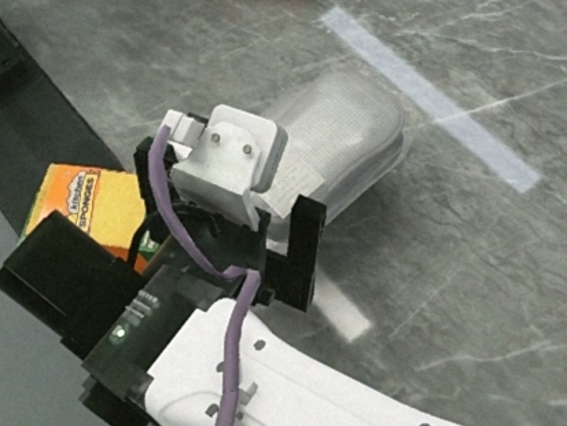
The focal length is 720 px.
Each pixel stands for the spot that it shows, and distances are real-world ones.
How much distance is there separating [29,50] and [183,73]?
0.181m

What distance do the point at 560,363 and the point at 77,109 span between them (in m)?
0.516

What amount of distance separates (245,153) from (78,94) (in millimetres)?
408

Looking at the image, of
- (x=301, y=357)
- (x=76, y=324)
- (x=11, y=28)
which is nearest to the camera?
(x=301, y=357)

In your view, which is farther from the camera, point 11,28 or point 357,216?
point 11,28

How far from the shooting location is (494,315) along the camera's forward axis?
62.0cm

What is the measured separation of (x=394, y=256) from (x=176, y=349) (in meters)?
0.361

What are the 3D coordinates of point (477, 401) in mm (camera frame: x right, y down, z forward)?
(154, 151, 590)

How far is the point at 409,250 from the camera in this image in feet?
2.135

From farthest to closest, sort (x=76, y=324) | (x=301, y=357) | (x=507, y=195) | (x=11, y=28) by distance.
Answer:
(x=11, y=28) > (x=507, y=195) > (x=76, y=324) > (x=301, y=357)

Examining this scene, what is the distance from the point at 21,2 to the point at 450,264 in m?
0.560

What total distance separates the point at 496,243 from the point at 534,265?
0.119 ft

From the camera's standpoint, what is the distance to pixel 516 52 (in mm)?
735

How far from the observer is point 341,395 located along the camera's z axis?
0.261 meters

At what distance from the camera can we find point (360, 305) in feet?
2.071

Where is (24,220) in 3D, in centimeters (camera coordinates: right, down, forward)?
(-25.3, 0.7, 69.2)

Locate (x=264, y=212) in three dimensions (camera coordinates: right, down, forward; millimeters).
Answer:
(-12, 0, 457)

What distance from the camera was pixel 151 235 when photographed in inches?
21.66

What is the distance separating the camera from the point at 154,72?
2.491 feet

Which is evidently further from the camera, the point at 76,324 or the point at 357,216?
the point at 357,216

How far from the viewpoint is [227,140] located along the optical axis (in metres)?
0.414

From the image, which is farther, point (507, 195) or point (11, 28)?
point (11, 28)

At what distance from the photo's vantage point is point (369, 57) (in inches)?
29.39
